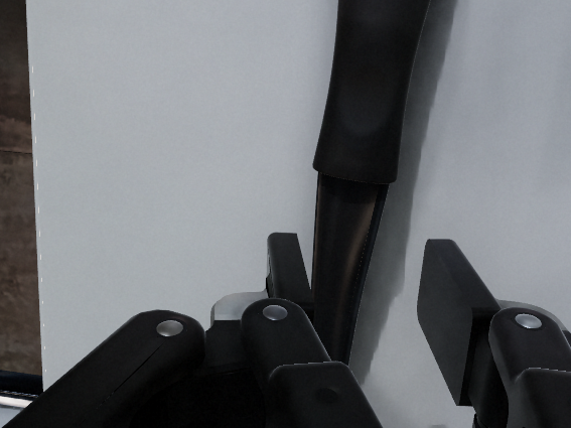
[request] Measure how far point (312, 394) and point (15, 137) are from each other. Use centimetres.
[reply] 115.8cm
[request] Measure how far point (2, 406) and point (352, 257) are from each other. Use centimetres.
[reply] 33.5cm
[request] Measure how far point (451, 314) and point (102, 101) are from each other. Use centimetres.
[reply] 13.5cm
[request] Find which of point (102, 101) and point (451, 314) lies farther from the camera.
[reply] point (102, 101)
[request] Estimate depth: point (2, 406). Use centimetres.
[reply] 45.5cm
[request] Could you estimate how far point (15, 137) is from the camera? Use centimetres.
[reply] 115.3cm
